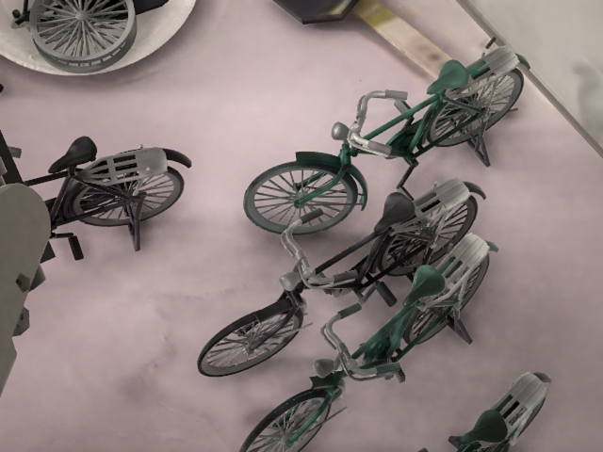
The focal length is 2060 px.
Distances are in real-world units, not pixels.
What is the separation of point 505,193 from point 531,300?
0.231ft

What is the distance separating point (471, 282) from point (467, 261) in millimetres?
55

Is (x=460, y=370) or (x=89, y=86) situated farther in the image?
(x=89, y=86)

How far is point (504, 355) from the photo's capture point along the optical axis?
1.15 meters

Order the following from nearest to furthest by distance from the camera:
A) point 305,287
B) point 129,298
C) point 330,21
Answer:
point 305,287, point 129,298, point 330,21

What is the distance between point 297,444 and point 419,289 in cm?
11.9

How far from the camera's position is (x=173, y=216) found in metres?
1.20

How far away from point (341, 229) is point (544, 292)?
4.80 inches

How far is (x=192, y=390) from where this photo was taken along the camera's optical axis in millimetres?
1143

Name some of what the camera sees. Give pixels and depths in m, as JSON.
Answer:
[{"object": "loose wheel", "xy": [40, 43], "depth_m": 1.229}, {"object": "green bicycle", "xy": [452, 71], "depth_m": 1.127}, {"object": "black bicycle", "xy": [392, 232], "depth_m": 1.101}]

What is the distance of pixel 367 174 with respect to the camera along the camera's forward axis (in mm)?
1205

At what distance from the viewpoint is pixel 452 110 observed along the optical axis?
1180 mm

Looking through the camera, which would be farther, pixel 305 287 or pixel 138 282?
pixel 138 282

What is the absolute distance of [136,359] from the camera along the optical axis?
45.39 inches

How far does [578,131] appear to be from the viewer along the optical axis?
1.22 metres

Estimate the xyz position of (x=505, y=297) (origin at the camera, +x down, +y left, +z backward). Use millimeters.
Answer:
(40, -116, -1166)

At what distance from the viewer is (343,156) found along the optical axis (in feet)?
3.71

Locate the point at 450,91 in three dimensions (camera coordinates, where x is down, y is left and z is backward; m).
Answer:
(-0.075, -0.083, -1.143)
